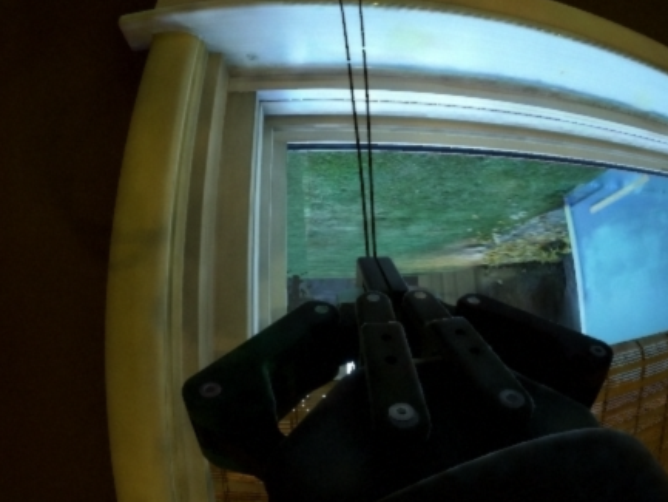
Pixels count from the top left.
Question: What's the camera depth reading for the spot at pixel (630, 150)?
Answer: approximately 389 mm

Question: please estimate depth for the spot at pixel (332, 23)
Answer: approximately 262 mm

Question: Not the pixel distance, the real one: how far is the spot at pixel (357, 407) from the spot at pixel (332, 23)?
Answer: approximately 283 mm

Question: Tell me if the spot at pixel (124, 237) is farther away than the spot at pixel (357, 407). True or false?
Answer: true

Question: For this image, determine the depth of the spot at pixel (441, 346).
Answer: approximately 96 mm

